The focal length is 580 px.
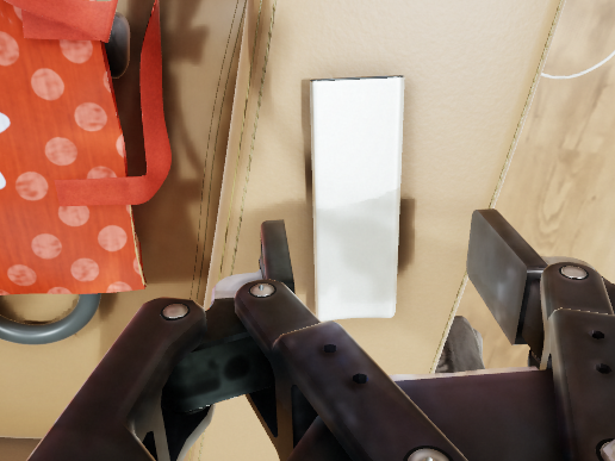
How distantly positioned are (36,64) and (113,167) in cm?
7.9

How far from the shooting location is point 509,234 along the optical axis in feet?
0.496

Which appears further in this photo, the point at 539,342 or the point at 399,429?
the point at 539,342

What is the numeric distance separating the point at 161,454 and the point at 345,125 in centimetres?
12.3

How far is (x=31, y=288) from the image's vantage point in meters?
0.421

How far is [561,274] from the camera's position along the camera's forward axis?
0.415 feet

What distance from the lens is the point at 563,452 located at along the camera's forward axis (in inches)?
3.26

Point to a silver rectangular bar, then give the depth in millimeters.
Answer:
(361,216), 205 millimeters

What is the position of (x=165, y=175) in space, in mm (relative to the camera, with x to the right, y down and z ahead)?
(-101, -39, 409)

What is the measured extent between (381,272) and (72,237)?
271 millimetres

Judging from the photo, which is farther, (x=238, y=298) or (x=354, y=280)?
(x=354, y=280)

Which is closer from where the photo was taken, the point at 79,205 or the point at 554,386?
the point at 554,386

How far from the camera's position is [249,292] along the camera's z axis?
4.76 inches

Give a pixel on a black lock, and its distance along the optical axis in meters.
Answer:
(11, 326), 0.473 meters

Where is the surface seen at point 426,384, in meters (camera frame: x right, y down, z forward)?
(0.020, 0.026, 0.098)

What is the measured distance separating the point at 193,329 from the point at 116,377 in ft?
0.062

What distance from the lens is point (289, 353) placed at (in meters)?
0.097

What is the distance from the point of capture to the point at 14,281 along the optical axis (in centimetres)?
41.6

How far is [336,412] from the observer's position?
8.3 cm
